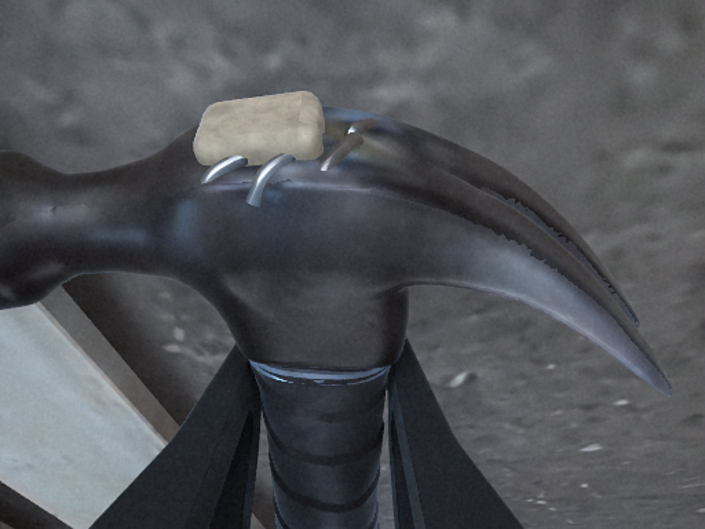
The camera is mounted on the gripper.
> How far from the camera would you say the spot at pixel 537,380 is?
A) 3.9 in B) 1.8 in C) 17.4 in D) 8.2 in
D
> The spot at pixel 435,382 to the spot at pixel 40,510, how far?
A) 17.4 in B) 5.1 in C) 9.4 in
C
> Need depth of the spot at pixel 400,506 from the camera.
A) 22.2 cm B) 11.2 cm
B
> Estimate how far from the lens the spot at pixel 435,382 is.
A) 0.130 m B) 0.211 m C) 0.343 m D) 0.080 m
B
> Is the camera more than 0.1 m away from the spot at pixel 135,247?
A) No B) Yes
A
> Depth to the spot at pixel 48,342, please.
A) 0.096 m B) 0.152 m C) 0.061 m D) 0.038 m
B
